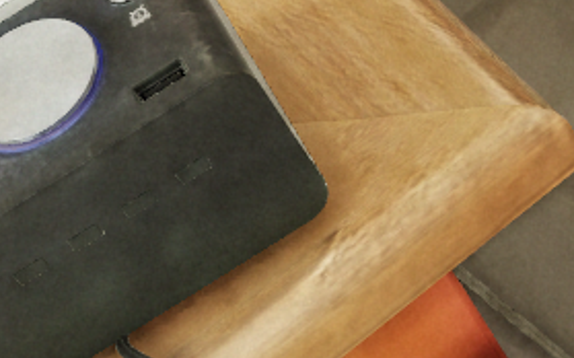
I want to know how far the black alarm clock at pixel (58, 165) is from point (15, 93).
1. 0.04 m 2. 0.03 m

2

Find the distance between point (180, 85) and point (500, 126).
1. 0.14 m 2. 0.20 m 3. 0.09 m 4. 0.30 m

3

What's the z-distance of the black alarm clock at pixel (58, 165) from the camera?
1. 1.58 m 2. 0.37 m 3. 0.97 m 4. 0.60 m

4

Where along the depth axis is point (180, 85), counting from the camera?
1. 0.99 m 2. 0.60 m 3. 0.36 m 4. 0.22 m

2

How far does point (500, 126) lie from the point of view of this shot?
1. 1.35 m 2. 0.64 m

2

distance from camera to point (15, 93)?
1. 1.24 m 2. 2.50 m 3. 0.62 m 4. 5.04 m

3

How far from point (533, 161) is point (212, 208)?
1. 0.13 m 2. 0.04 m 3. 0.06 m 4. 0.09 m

4

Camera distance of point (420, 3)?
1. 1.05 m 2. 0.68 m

2

